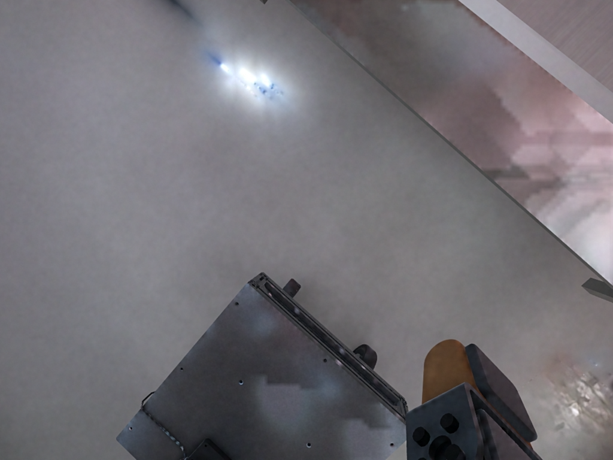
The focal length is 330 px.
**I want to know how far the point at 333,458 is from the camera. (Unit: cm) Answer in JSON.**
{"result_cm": 80.7}

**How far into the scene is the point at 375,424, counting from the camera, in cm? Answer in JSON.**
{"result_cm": 78.3}

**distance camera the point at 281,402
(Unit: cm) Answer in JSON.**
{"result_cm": 81.6}

